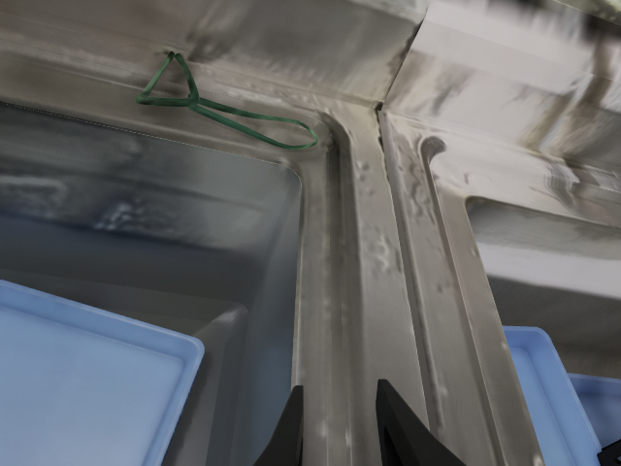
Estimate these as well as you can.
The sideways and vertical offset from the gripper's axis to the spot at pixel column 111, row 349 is 23.4 centimetres to the left and 18.4 centimetres down.
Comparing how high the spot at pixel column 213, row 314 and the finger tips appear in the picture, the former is higher.
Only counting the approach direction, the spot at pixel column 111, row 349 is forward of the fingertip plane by 22.4 centimetres.
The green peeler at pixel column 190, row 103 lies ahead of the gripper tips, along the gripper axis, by 21.5 centimetres.
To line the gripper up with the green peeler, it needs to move 10.6 centimetres to the left.
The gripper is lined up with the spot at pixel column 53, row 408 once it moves 26.7 centimetres to the left and 20.5 centimetres down.
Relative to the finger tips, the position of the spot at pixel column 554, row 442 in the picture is lower.
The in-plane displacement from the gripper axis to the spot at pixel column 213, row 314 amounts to 13.7 centimetres to the left and 19.0 centimetres down.
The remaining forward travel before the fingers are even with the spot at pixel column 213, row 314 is 29.7 centimetres.
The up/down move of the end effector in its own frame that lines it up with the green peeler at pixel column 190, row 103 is 7.9 centimetres up.
